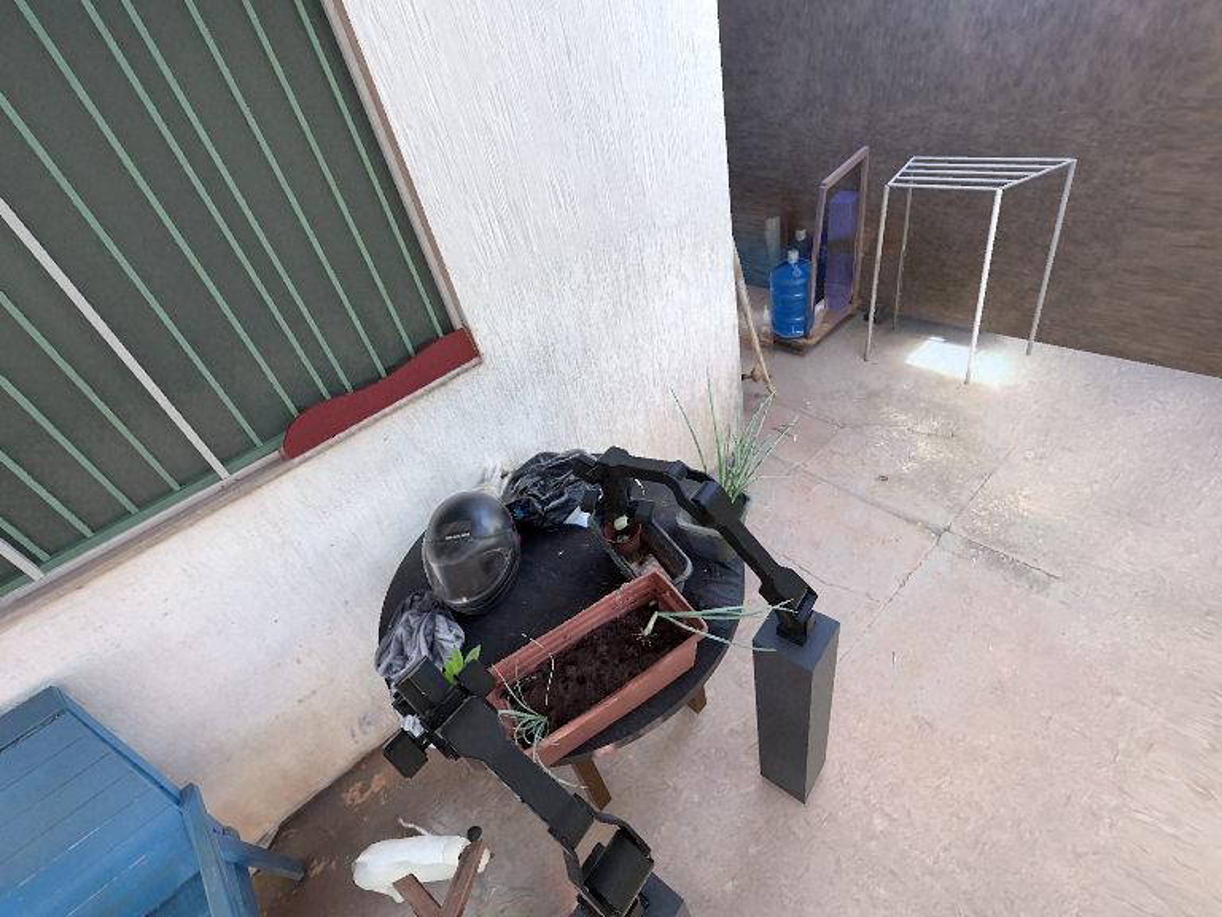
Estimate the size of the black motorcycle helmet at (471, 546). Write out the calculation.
Real size ≈ 30.8 cm
Endpoints: (465, 612), (477, 490)
Size in pixels = sqrt((477 - 465)^2 + (612 - 490)^2) = 123 px
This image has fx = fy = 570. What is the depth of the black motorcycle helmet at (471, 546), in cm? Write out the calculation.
Distance = focal length * real size / size in pixels = 570 * 30.8 / 123 = 142.7 cm
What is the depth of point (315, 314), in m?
1.454
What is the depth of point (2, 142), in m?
1.015
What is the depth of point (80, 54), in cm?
103.7
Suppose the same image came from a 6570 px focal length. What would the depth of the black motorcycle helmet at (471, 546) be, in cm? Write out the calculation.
Distance = focal length * real size / size in pixels = 6570 * 30.8 / 123 = 1645.2 cm
